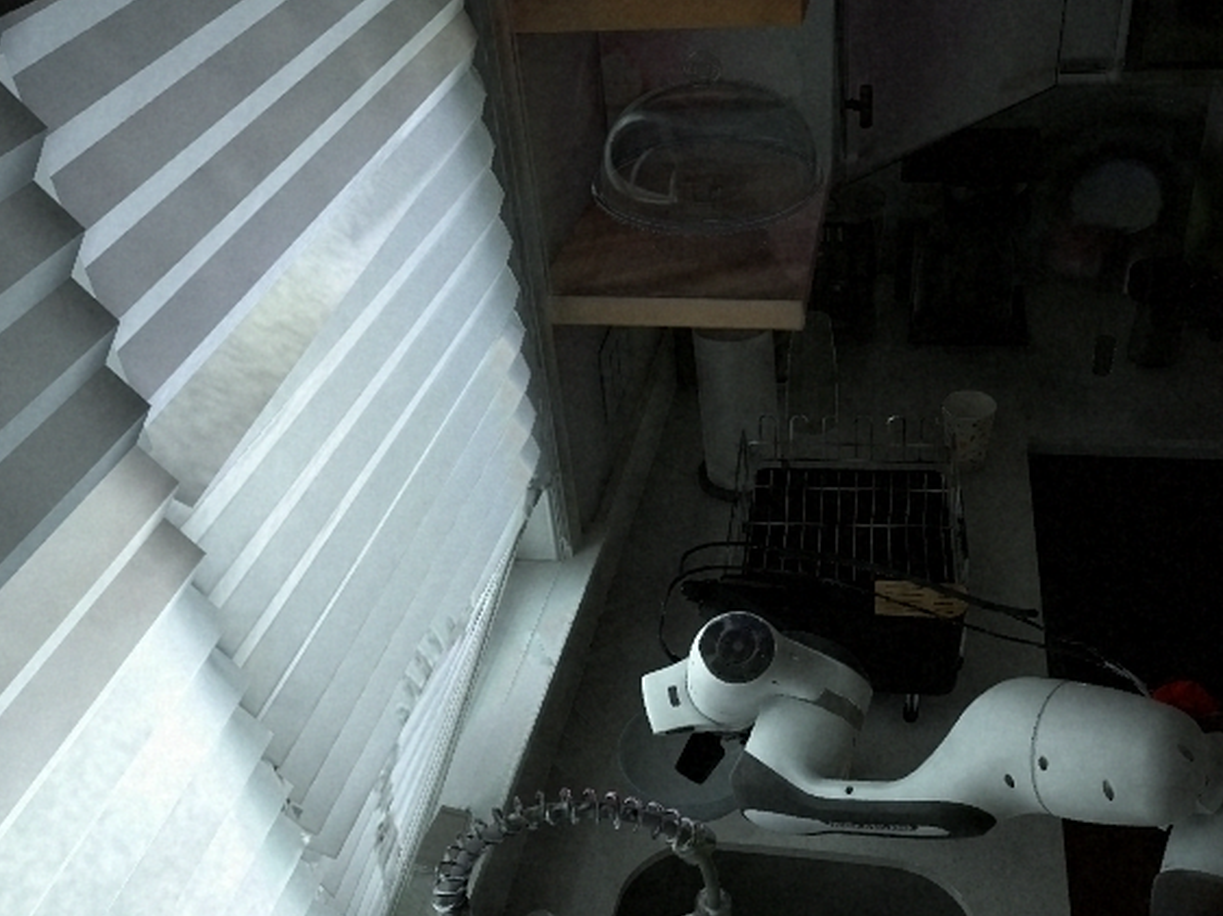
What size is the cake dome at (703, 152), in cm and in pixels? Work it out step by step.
Actual size ≈ 23.3 cm
Edges: (627, 107), (791, 204)
Size in the image = √((791 - 627)² + (204 - 107)²) = 191 px
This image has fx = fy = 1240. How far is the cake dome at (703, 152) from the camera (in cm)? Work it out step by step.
Distance = focal length × actual size / size in the image = 1240 × 23.3 / 191 = 151.3 cm
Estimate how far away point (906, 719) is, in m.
1.597
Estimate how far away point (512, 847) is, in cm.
144.6
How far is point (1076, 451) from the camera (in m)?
2.112
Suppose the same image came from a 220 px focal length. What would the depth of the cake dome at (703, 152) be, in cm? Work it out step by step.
Distance = focal length × actual size / size in the image = 220 × 23.3 / 191 = 26.8 cm
